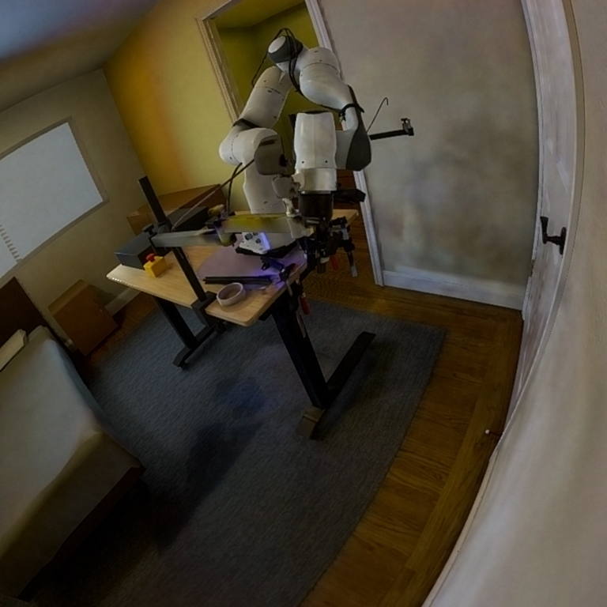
### What's the z-distance of the point at (322, 7) from the camera? (Unit: feet)
3.4 feet

### How far back from the lens is the emergency stop box at (157, 269)? (Unit: feet)
4.1 feet

### Could you estimate how far the point at (304, 318) is from the camera? (Unit: feet)
6.6 feet

### what depth is the point at (204, 480) at
(Unit: feet)
4.2 feet

### In three-dimensional space, how far apart are the emergency stop box at (157, 269) and the point at (530, 167)? (Unit: feet)
5.6 feet

### What's the as-the-crow-flies distance from the point at (525, 51) to the point at (201, 430)? (Unit: feet)
7.7 feet

